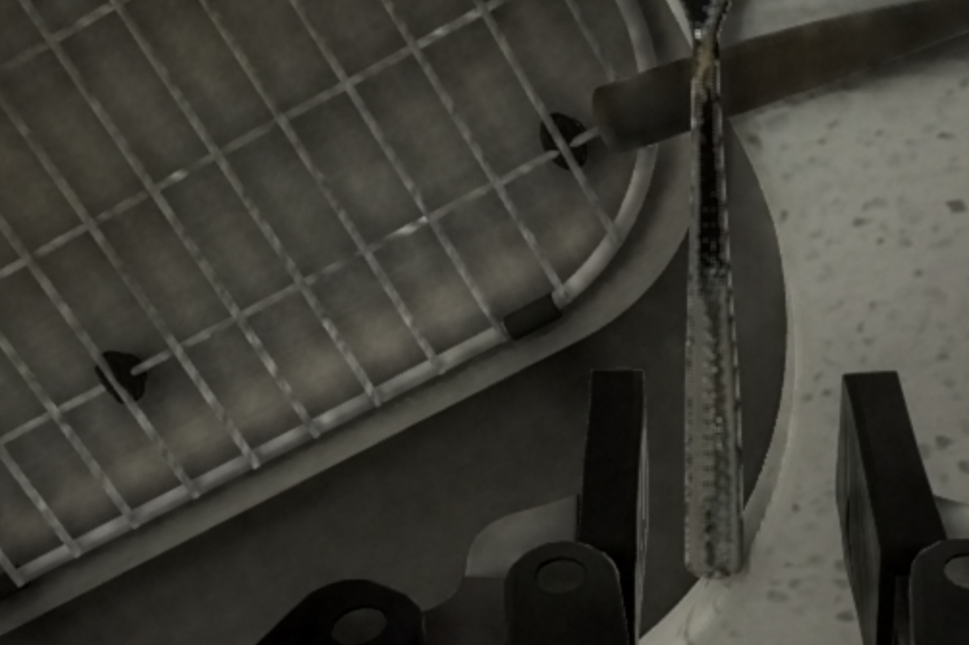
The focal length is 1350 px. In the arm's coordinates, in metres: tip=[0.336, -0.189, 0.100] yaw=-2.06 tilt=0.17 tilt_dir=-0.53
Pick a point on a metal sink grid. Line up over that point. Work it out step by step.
Metal sink grid: pixel (128, 365)
Spot straight below the gripper: (722, 253)
Error right in the picture ≈ -0.208 m
Error up in the picture ≈ -0.114 m
Picture right, in the arm's axes = (cos(yaw), sin(yaw)) = (cos(-2.06), sin(-2.06)) = (-0.470, -0.883)
Picture up, in the arm's axes = (-sin(yaw), cos(yaw)) = (0.883, -0.470)
Move = error right × picture right + error up × picture up = -0.208 × (-0.470, -0.883) + (-0.114) × (0.883, -0.470) = (-0.003, 0.237) m
New position = tip + move = (0.336, -0.189) + (-0.003, 0.237) = (0.333, 0.048) m
Distance to move = √((-0.003)² + 0.237²) = 0.237 m
Lined up before the move (within 0.02 m)? 0.237 ≥ 0.02, so no
